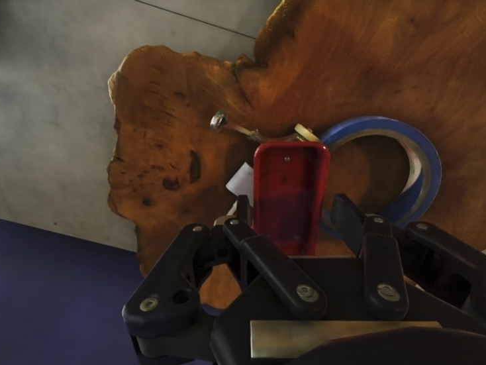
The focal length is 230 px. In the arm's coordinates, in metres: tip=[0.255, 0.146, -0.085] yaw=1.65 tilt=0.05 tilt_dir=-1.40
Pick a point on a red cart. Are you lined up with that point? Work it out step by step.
Red cart: at (287, 163)
Going straight down, the gripper lands at: (287, 197)
Gap right in the image ≈ -0.001 m
Gap up in the image ≈ 0.026 m
Image right, in the arm's axes = (cos(yaw), sin(yaw)) = (cos(1.65), sin(1.65)) = (-0.079, 0.997)
Image up, in the arm's axes = (-sin(yaw), cos(yaw)) = (-0.997, -0.079)
Move = gap right · image right + gap up · image up = -0.001 · (-0.079, 0.997) + 0.026 · (-0.997, -0.079) = (-0.026, -0.003) m
Target = tip + move = (0.255, 0.146) + (-0.026, -0.003) = (0.229, 0.143) m
Distance to move = √((-0.026)² + (-0.003)²) = 0.026 m
Lined up (within 0.02 m)? 0.026 ≥ 0.02, so no
